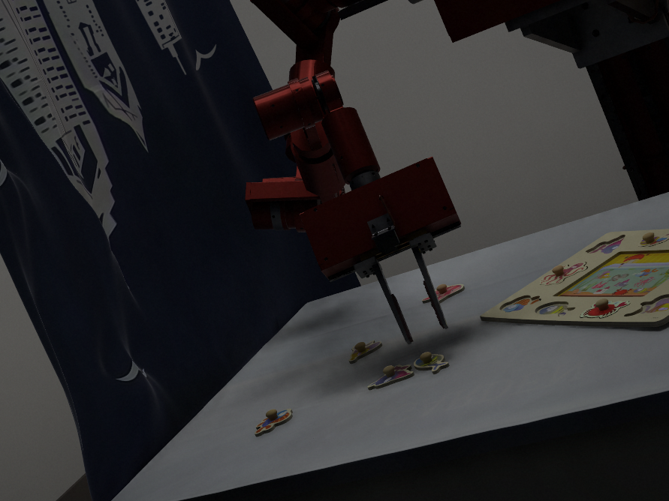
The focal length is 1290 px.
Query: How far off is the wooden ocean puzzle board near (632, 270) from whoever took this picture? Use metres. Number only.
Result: 1.4
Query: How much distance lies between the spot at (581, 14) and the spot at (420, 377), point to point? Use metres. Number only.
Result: 0.7
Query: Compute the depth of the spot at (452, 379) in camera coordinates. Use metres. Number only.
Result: 1.3
